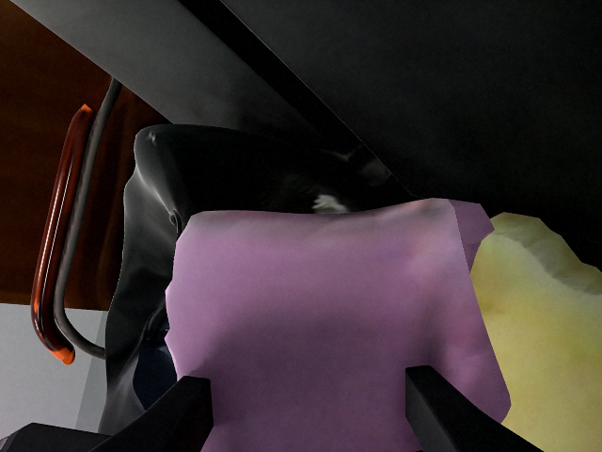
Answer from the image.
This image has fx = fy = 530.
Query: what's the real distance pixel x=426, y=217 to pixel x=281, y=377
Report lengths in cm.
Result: Just about 4.0 centimetres.
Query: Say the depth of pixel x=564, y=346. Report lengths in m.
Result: About 0.272 metres from the camera.
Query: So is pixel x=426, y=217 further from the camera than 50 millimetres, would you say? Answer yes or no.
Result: Yes.
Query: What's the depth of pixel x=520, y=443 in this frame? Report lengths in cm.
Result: 6.8 centimetres from the camera.
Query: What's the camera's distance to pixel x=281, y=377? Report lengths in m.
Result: Approximately 0.092 metres.
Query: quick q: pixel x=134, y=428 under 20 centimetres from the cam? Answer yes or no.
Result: Yes.
